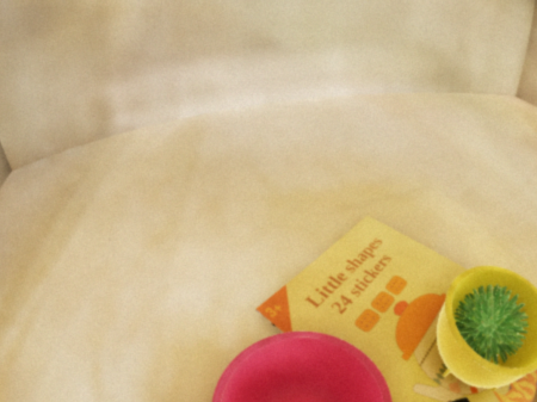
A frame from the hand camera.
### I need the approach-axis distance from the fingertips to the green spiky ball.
2.0 cm

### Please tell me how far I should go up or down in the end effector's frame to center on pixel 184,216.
up: 2.7 cm

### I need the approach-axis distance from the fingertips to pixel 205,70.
31.8 cm

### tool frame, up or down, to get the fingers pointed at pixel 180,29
up

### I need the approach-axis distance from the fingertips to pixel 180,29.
28.6 cm

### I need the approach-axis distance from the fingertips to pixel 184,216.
13.3 cm

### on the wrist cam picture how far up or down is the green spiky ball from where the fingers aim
up: 1.2 cm

